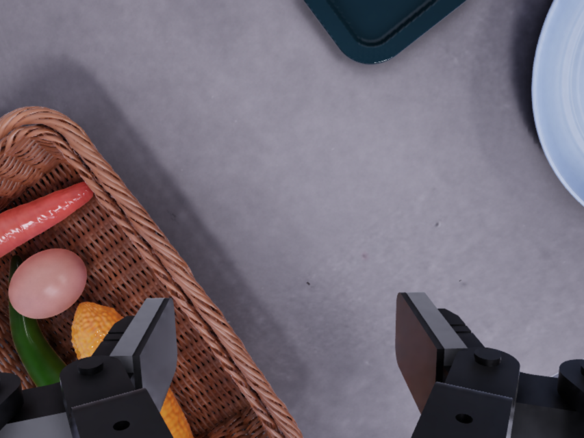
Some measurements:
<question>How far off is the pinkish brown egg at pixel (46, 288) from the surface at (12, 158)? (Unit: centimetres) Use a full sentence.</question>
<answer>As the crow flies, the surface at (12, 158) to the pinkish brown egg at pixel (46, 288) is 8.6 centimetres.</answer>
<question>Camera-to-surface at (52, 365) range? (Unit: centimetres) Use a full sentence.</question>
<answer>From where the picture was taken, the surface at (52, 365) is about 38.8 centimetres away.</answer>
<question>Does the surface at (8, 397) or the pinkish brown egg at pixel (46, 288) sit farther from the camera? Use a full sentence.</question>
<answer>When the surface at (8, 397) and the pinkish brown egg at pixel (46, 288) are compared by camera distance, the farther is the pinkish brown egg at pixel (46, 288).</answer>
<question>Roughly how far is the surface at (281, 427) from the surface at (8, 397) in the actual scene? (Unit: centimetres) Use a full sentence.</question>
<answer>The real-world distance between the surface at (281, 427) and the surface at (8, 397) is approximately 26.2 centimetres.</answer>
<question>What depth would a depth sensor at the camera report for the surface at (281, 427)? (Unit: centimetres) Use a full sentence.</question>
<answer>The surface at (281, 427) sits 33.7 centimetres from the camera.</answer>
